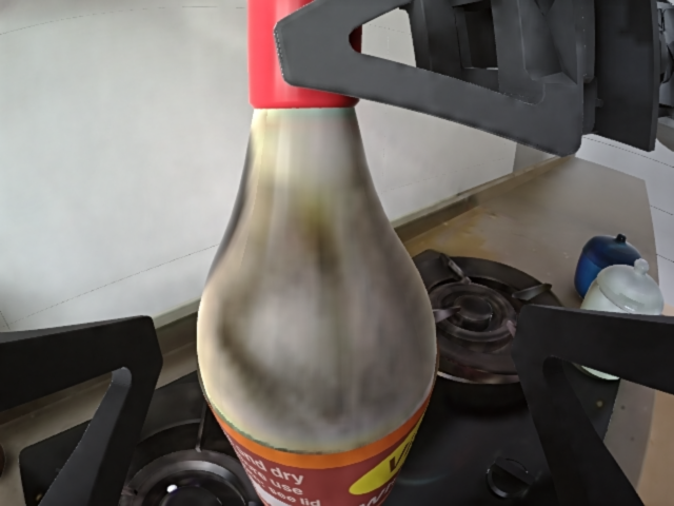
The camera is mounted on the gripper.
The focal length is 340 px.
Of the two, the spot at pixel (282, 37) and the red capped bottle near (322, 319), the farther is the red capped bottle near (322, 319).
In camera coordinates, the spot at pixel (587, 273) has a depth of 0.479 meters.
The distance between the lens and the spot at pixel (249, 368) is 0.085 meters.
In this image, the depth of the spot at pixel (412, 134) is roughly 0.612 meters.
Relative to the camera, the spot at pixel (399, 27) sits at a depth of 0.489 meters.
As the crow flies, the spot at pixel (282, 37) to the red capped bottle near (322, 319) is 0.065 meters.
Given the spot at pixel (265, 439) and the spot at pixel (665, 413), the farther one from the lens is the spot at pixel (665, 413).
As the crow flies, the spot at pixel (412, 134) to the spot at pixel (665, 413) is 1.667 meters.
